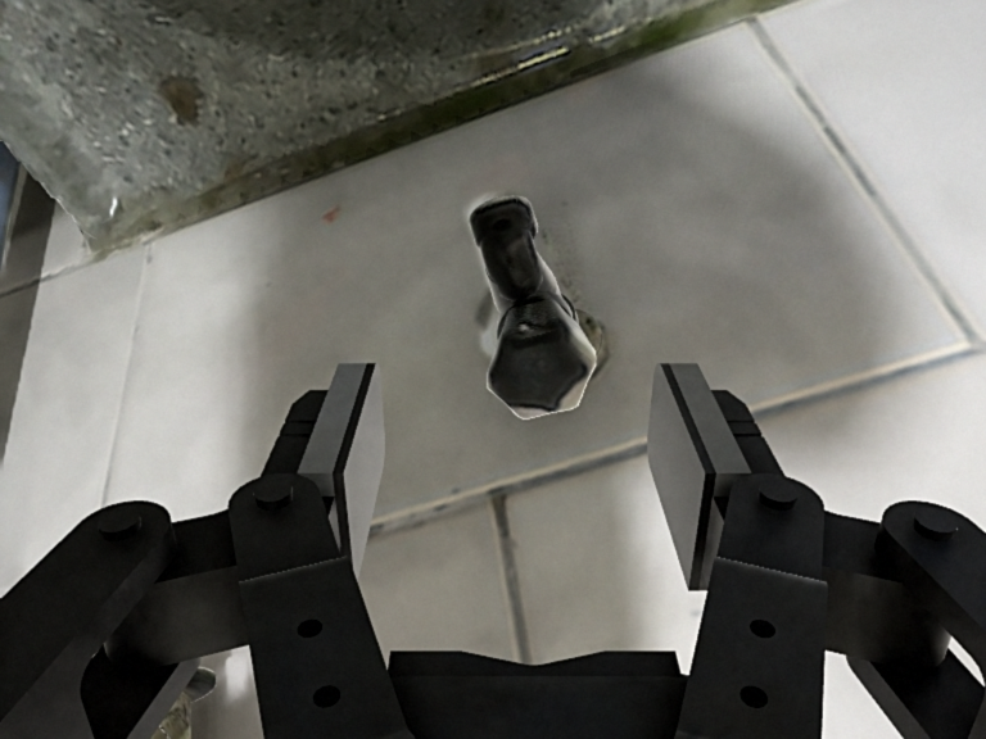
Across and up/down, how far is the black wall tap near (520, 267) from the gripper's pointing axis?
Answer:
0.4 centimetres to the right; 1.3 centimetres down
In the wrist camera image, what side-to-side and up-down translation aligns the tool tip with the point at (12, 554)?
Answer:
19.8 centimetres to the left; 14.5 centimetres down
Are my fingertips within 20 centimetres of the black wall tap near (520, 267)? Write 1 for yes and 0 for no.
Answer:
1
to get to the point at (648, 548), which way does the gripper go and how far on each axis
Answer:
4.3 centimetres to the right; 8.9 centimetres down; 6.9 centimetres forward
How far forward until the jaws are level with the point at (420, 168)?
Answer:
27.5 centimetres
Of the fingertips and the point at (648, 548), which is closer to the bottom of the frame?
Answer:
the point at (648, 548)
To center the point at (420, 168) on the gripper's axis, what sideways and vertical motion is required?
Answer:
4.0 centimetres to the left; 2.6 centimetres down
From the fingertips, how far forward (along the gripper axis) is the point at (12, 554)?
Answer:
13.1 centimetres
